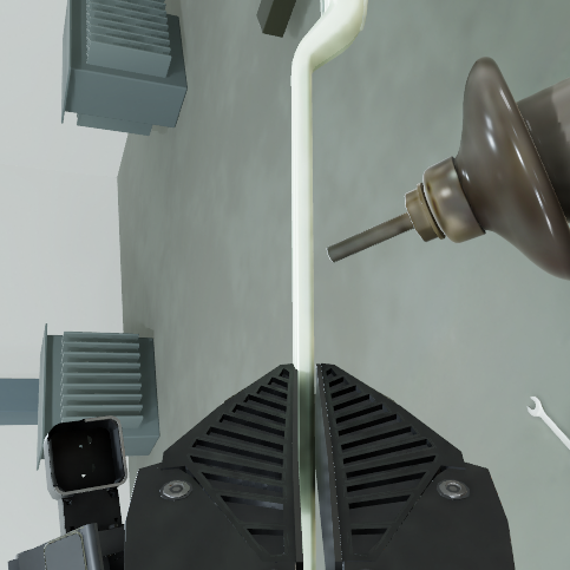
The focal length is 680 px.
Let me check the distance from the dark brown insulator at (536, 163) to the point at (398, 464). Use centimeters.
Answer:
They're about 23.1 cm apart.
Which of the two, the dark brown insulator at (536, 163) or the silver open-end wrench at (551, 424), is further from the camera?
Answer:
The silver open-end wrench is more distant.
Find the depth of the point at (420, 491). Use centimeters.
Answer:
11.8 cm or so.
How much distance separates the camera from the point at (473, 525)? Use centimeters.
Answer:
Its depth is about 11.0 cm.
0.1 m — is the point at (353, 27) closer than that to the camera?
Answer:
No.
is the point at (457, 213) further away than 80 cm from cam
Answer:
No.
